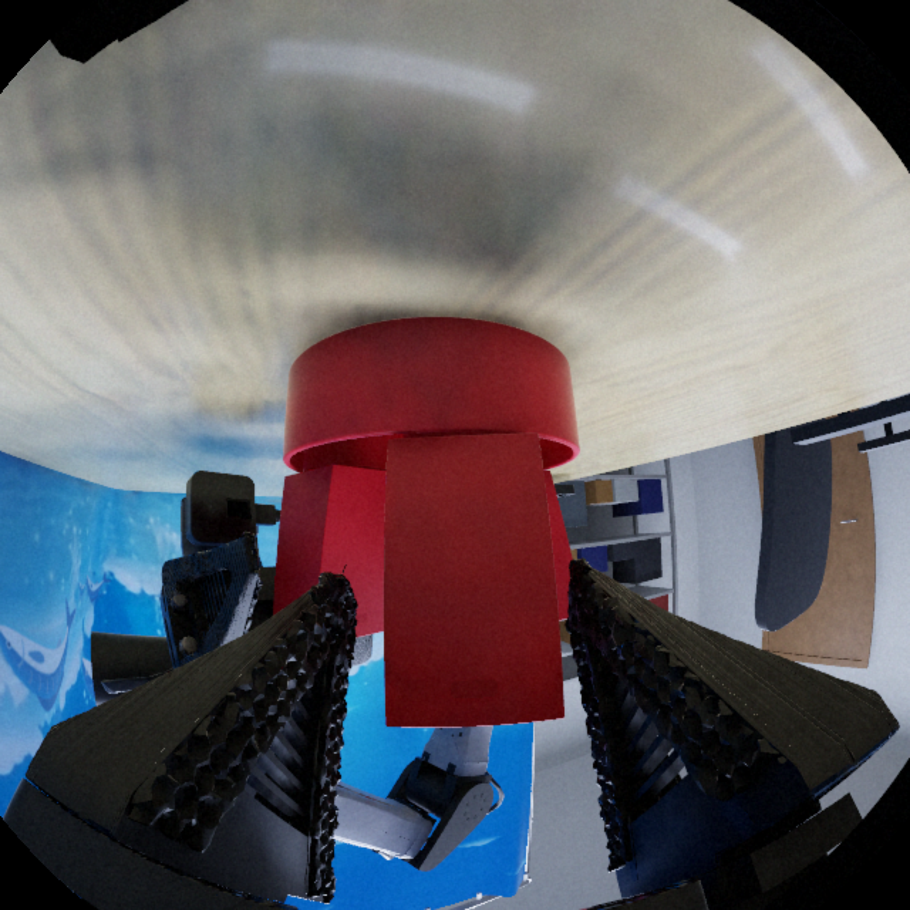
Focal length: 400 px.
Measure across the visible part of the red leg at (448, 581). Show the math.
True size ≈ 3.5 cm
Opposite edges: (384, 584), (555, 577)
Size in pixels = √((555 − 384)² + (584 − 577)²) = 171 px
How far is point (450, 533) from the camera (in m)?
0.081
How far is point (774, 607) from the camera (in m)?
0.663
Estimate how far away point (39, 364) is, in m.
0.082
